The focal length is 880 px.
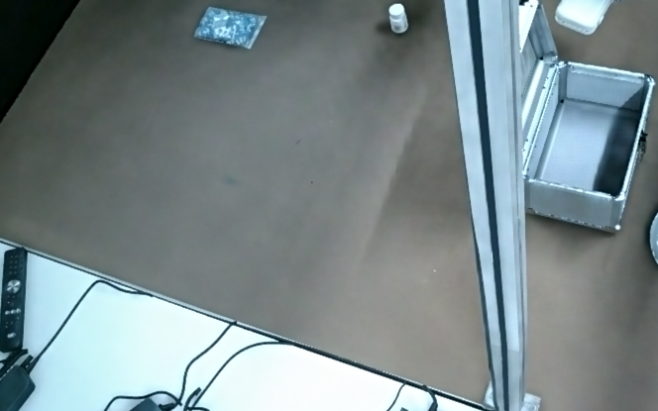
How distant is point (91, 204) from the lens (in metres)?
1.771

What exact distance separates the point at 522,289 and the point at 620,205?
47.8 cm

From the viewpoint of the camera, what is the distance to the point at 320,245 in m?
1.624

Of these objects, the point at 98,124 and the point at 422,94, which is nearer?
the point at 422,94

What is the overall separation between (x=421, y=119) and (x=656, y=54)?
0.449 meters

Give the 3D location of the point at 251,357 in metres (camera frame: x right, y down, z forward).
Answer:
(-0.136, 0.264, 1.547)

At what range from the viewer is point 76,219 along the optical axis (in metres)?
1.760

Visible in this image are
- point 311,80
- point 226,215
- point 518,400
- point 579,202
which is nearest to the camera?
point 518,400

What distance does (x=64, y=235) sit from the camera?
5.732 feet

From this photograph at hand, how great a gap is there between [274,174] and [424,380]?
1.648ft

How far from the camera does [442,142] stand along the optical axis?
1.679 m

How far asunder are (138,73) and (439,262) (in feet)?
2.654

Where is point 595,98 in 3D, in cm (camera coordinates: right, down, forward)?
(48.1, -19.4, 162.5)

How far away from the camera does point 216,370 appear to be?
60.91 inches

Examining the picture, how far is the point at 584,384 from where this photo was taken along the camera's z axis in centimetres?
141.5

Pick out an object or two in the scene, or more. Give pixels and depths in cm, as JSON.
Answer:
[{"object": "black remote control", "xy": [7, 324], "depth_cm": 165.4}]

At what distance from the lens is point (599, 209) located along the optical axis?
147.0cm

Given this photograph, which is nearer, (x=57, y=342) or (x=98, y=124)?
(x=57, y=342)
